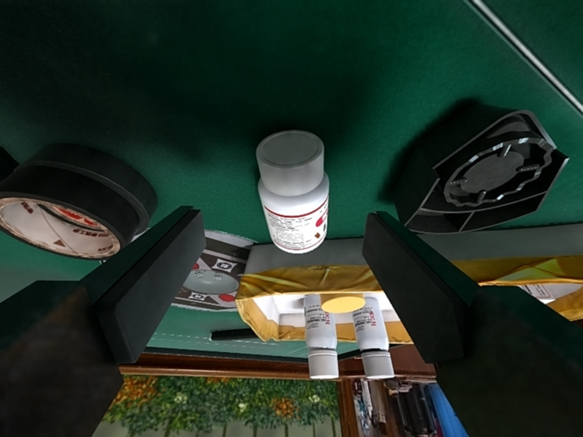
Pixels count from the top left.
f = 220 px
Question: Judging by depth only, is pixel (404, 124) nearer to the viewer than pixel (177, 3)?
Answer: No.

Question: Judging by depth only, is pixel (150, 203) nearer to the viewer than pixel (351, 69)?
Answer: No.

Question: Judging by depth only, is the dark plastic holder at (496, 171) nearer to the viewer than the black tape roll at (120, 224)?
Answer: Yes.

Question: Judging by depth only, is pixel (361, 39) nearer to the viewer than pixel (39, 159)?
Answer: Yes.

